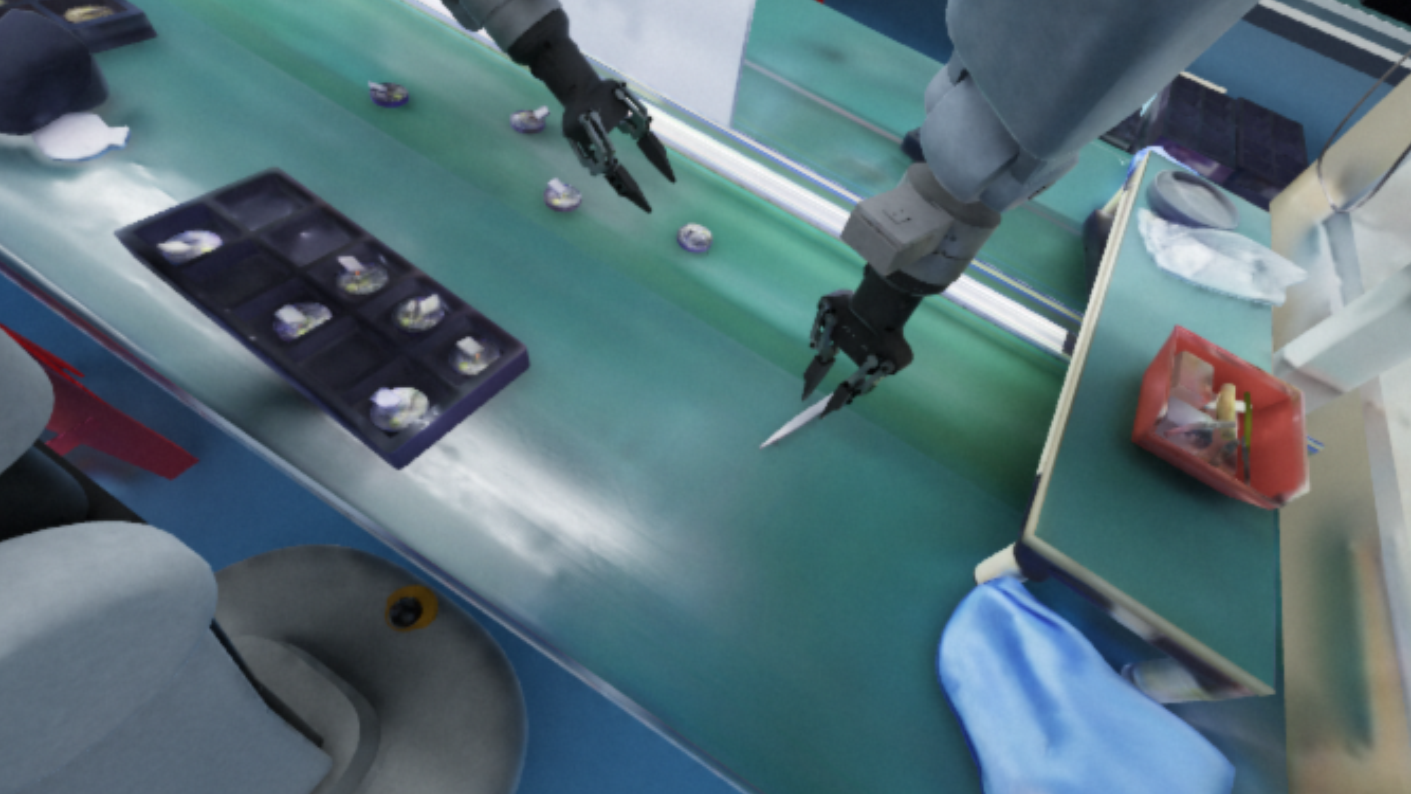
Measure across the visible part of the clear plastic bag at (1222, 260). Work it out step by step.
Physical size ≈ 19.7 cm
Edges: (1140, 235), (1295, 283)
Size in pixels = √((1295 − 1140)² + (283 − 235)²) = 162 px
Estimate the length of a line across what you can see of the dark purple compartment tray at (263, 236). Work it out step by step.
Physical size ≈ 15.7 cm
Edges: (267, 366), (373, 235)
Size in pixels = √((373 − 267)² + (366 − 235)²) = 169 px
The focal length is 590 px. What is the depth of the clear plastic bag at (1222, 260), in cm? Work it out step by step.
Depth = focal length × physical size / size in pixels = 590 × 19.7 / 162 = 71.7 cm
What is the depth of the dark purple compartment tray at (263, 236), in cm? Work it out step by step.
Depth = focal length × physical size / size in pixels = 590 × 15.7 / 169 = 54.8 cm
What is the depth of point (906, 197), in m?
0.387
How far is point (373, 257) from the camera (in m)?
0.586
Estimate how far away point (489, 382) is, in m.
0.519
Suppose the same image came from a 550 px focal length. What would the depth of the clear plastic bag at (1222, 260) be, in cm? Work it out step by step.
Depth = focal length × physical size / size in pixels = 550 × 19.7 / 162 = 66.9 cm
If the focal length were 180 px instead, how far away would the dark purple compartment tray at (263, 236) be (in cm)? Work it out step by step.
Depth = focal length × physical size / size in pixels = 180 × 15.7 / 169 = 16.7 cm
